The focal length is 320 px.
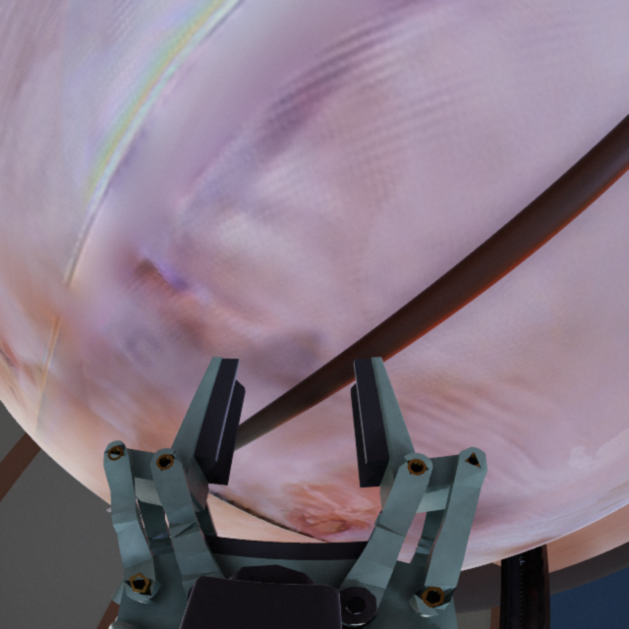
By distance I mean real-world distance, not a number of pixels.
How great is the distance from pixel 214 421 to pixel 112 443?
3.8cm

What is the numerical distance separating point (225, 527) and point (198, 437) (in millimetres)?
463

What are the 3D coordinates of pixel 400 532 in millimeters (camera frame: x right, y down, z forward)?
(23, 58, 70)

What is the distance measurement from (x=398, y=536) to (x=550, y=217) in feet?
0.40

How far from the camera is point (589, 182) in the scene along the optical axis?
85mm

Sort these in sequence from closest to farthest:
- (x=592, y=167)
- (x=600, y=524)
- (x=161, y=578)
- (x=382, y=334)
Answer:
(x=161, y=578)
(x=592, y=167)
(x=382, y=334)
(x=600, y=524)

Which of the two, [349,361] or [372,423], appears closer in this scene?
[372,423]

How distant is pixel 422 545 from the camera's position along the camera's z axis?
89 millimetres

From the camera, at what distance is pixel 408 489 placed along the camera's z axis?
0.08 m

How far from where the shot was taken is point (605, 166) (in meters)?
0.08

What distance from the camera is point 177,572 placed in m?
0.06

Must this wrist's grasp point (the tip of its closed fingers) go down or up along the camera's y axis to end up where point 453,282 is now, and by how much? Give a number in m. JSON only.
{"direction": "up", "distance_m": 0.039}

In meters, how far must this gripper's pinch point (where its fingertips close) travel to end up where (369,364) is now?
0.03

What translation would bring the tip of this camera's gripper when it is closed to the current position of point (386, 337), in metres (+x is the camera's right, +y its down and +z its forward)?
(0.042, -0.015, 0.004)

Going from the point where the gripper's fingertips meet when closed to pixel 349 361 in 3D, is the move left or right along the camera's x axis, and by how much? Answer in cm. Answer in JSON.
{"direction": "right", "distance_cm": 2.6}

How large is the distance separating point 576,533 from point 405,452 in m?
1.91

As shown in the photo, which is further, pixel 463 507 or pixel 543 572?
pixel 543 572

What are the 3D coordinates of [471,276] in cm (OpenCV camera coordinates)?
(6.4, -1.6, 12.1)

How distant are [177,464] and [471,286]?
12.7cm

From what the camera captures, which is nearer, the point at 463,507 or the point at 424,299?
the point at 463,507

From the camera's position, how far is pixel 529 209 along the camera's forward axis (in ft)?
0.34

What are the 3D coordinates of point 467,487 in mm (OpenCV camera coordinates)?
(46, 52, 80)

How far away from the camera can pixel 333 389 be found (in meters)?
0.17

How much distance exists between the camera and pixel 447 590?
5.6cm

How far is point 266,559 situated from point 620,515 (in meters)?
1.97

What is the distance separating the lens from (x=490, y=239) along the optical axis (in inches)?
4.63

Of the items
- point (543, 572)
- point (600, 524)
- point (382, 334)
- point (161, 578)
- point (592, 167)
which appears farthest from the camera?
point (600, 524)
